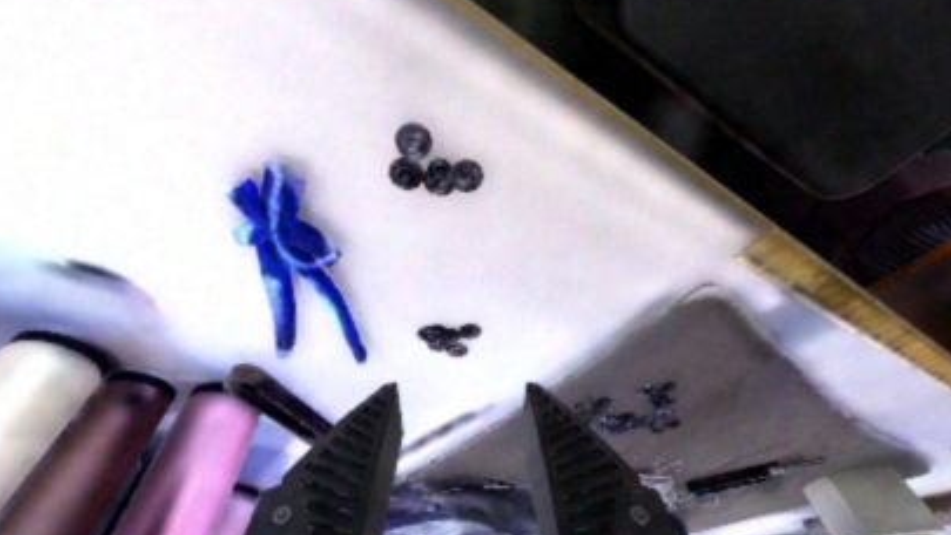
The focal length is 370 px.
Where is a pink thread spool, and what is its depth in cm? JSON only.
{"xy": [198, 465], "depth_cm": 16.0}
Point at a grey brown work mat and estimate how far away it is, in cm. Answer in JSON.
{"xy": [736, 407], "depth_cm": 21.9}
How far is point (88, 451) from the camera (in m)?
0.151
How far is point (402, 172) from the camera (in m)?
0.111
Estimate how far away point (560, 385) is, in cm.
19.6
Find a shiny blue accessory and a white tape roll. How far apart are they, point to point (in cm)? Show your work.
Shiny blue accessory: at (259, 205), depth ~ 11.2 cm
White tape roll: at (862, 517), depth ~ 27.9 cm
Offset across the image ~ 40.8 cm
Depth offset = 27.9 - 11.2 = 16.7 cm
Straight-line distance = sqrt(offset across the image**2 + depth offset**2) = sqrt(40.8**2 + 16.7**2) = 44.1 cm
